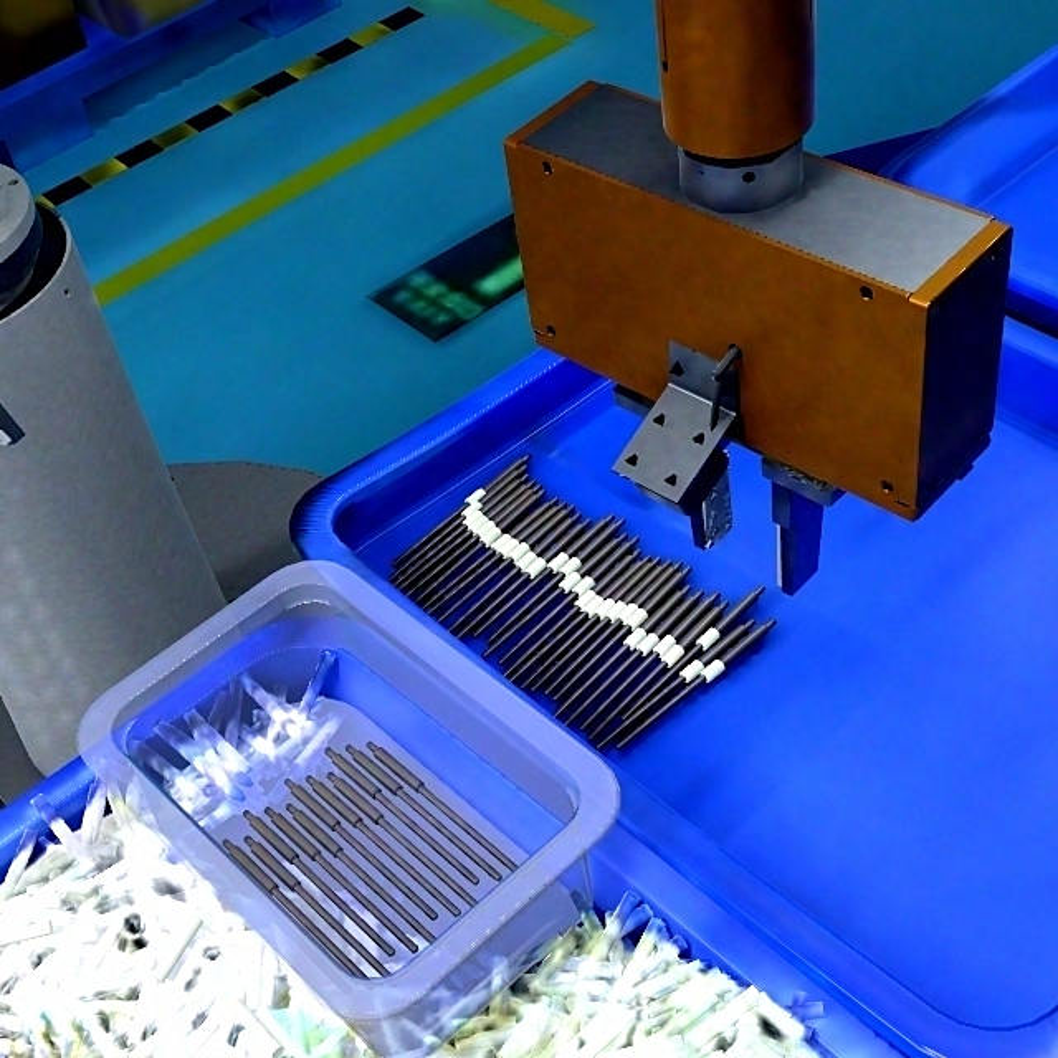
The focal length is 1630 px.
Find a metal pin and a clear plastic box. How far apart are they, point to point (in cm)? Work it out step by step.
Metal pin: pixel (286, 875), depth ≈ 59.5 cm
Clear plastic box: pixel (308, 597), depth ≈ 62.6 cm
Offset in the image plane ≈ 10.0 cm
Depth offset = 62.6 - 59.5 = 3.1 cm
Distance = √(offset in the image plane² + depth offset²) = √(10.0² + 3.1²) = 10.5 cm
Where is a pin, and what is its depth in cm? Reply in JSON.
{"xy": [579, 574], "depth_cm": 69.5}
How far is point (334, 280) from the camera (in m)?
2.223
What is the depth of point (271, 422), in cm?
202.6
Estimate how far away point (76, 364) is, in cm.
99.2
